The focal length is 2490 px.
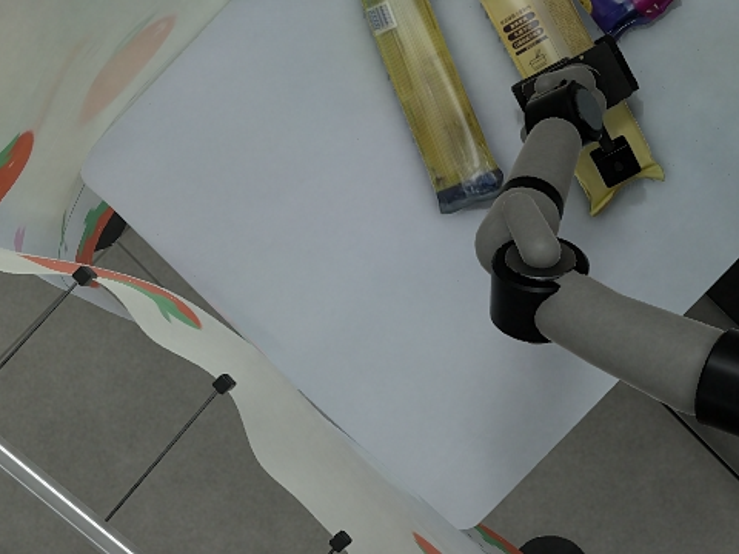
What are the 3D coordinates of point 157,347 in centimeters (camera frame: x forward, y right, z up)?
(354.3, -30.2, -10.0)

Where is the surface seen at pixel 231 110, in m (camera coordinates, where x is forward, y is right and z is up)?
(2.788, -0.154, 0.187)

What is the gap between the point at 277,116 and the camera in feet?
9.13

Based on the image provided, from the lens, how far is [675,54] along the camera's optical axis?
107.74 inches

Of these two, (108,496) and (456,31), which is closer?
(456,31)

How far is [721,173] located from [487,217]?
0.51m

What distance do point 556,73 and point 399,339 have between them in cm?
38.6

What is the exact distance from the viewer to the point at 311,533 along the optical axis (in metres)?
3.52

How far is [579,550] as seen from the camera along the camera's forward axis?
3.47 metres

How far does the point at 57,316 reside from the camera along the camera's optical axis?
3559 millimetres

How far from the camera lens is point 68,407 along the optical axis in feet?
11.67

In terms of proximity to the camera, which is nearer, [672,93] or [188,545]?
[672,93]

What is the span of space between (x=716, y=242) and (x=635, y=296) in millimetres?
106

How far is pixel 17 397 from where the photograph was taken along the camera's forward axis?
356.4cm

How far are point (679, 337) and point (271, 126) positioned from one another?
0.77 m

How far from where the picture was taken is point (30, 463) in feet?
5.91

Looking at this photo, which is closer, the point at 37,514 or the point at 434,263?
the point at 434,263

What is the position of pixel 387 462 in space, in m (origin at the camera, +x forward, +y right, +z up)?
(2.764, 0.020, -0.206)

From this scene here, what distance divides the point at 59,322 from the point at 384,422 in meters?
0.92

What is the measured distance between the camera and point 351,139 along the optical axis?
277.3 cm

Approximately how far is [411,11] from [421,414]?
0.45 metres
